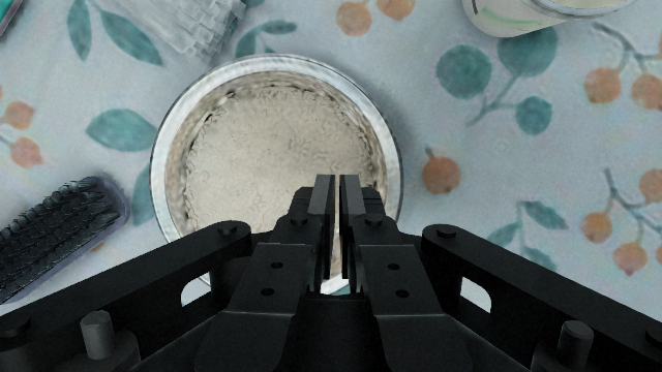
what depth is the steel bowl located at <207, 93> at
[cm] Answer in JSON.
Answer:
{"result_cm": 22.2}
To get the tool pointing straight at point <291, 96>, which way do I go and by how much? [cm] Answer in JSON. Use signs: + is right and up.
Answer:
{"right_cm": -2.6, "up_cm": 2.3}
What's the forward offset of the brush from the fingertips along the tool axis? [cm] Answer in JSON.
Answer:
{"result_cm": 6.9}
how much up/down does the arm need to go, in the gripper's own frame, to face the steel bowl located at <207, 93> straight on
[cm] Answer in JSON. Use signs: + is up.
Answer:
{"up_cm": 2.7}
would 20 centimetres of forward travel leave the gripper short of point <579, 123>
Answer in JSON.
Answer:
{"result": false}
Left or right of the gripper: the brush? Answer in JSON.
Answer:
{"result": "left"}
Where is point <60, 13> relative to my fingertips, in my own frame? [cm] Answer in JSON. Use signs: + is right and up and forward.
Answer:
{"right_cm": -16.6, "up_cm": 6.5, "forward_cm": 13.0}
